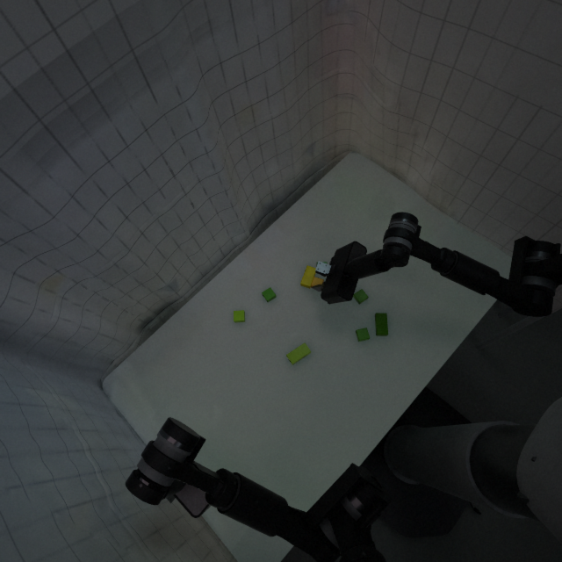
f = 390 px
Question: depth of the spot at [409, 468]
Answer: around 1.24 m

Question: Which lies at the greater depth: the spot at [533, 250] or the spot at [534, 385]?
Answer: the spot at [534, 385]

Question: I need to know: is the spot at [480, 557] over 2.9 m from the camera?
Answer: no

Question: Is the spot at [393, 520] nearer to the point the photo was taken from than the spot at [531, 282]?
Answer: no

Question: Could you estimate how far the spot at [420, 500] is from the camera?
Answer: around 1.46 m

